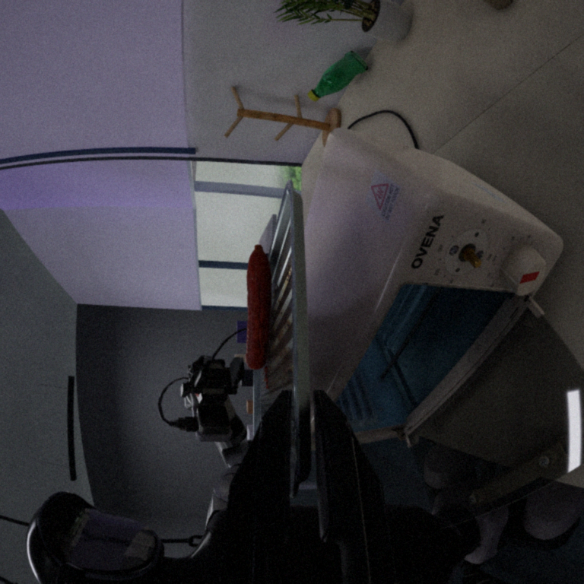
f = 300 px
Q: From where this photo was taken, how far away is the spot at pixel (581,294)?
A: About 0.161 meters.
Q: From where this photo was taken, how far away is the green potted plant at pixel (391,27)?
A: About 0.347 meters.
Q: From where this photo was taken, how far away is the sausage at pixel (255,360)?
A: About 0.215 meters.
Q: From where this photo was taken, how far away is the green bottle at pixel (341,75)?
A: About 0.518 meters.
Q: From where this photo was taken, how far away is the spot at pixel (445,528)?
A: About 0.246 meters.
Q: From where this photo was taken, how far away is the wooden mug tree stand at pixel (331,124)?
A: About 0.706 meters.
